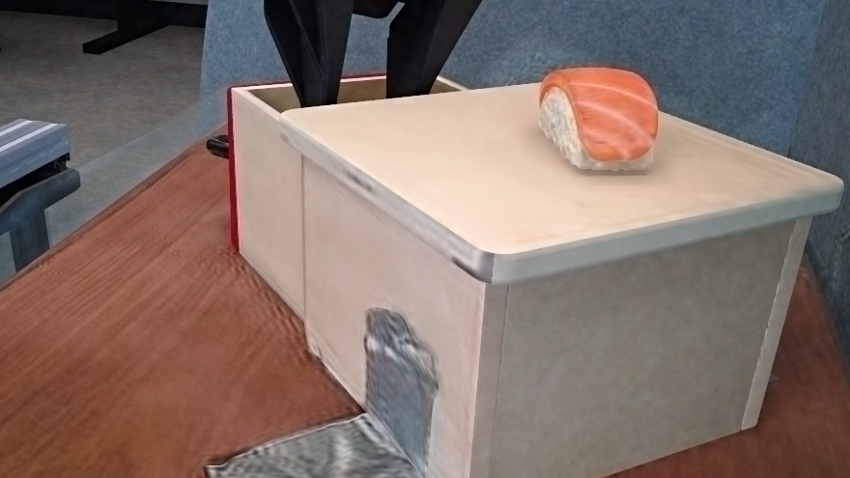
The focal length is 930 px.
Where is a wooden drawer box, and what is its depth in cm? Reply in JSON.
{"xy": [581, 361], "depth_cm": 29.6}
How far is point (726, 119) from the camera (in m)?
0.72
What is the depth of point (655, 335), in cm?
30.8
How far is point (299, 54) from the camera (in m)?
0.42
